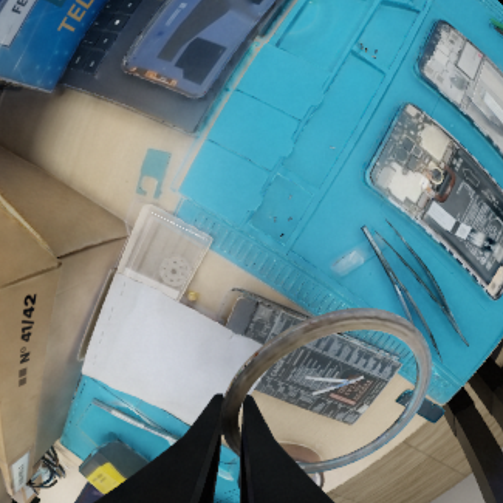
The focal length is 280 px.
Is the blue work mat at (294, 135) less than 0.09 m from the gripper's fingertips? Answer: No
Looking at the wrist feed, should the fingers be moved up or down to point at the disassembled phone at (496, 232)? Answer: up
How far is the blue phone back cover at (208, 23) from the end effector fingertips? (Unit: meters) Just the number. Answer: 0.232
In image terms, is the disassembled phone at (496, 232) left of the end effector? Answer: No
How much reach is still needed along the approach axis to get level with the disassembled phone at (496, 232)? (Unit: meters) Just the number. Answer: 0.082
